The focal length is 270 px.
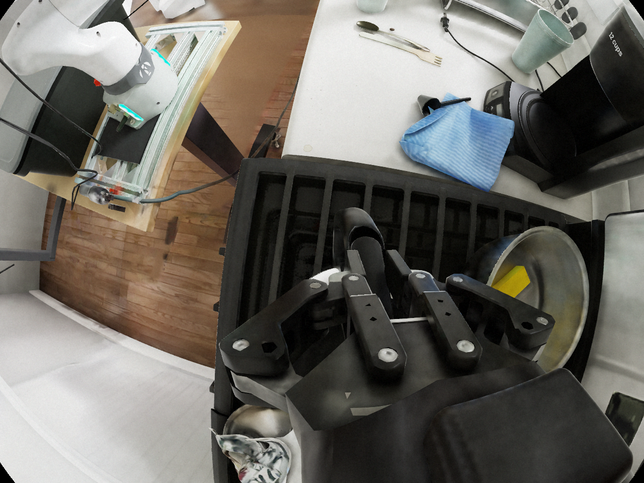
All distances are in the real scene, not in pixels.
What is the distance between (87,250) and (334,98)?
6.171 ft

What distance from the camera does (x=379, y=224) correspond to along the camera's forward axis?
1.209ft

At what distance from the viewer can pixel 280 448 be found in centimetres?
26.9

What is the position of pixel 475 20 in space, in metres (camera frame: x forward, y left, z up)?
(0.387, -0.343, 0.493)

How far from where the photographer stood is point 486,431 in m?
0.024

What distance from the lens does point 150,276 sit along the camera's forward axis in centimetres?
130.5

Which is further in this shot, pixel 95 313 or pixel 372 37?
pixel 95 313

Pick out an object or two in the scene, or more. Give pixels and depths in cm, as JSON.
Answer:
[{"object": "blue cloth", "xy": [483, 141], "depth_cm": 35.3}, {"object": "wooden fork", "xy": [427, 58], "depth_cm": 37.9}, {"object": "metal spoon", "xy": [363, 23], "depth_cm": 38.7}, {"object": "stove grates", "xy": [382, 178], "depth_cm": 33.7}, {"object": "green cup", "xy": [534, 48], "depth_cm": 30.1}]

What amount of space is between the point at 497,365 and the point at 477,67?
543 mm

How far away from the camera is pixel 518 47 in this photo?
0.339 metres

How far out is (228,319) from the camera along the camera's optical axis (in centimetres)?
33.0

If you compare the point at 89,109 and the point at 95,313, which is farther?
the point at 95,313

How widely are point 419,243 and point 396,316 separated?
0.236 m

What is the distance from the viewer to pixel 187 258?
4.280 ft

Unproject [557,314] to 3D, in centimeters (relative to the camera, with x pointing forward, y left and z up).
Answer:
(27.1, -33.6, -10.5)

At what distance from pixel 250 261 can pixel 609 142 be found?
20.50 inches

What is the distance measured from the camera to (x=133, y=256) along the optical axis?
131.6 cm

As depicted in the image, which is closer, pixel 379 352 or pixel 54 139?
pixel 379 352
